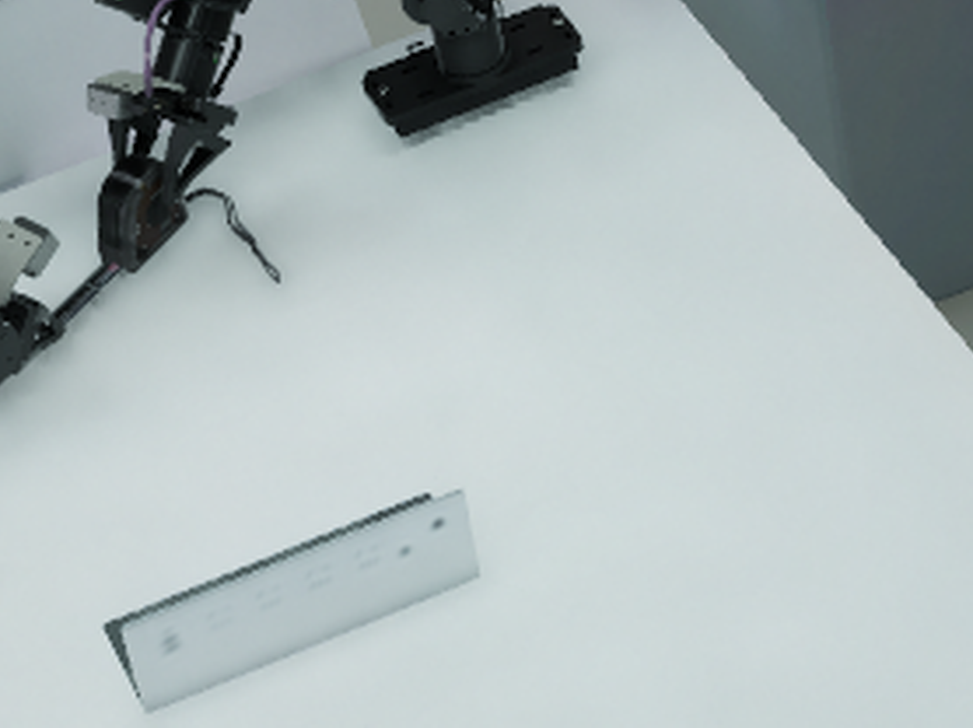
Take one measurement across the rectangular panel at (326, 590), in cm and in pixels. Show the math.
Real span ≈ 29.4 cm
Opposite edges: (133, 670), (472, 531)
Span in pixels = sqrt((472 - 133)^2 + (670 - 531)^2) = 366 px
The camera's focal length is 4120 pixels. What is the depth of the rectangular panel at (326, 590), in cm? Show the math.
Distance = focal length * real span / span in pixels = 4120 * 29.4 / 366 = 331.0 cm
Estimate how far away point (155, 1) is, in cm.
369.5
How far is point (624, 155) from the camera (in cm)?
370.9
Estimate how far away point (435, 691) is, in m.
3.248
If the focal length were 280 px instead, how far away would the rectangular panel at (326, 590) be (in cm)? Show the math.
Distance = focal length * real span / span in pixels = 280 * 29.4 / 366 = 22.5 cm
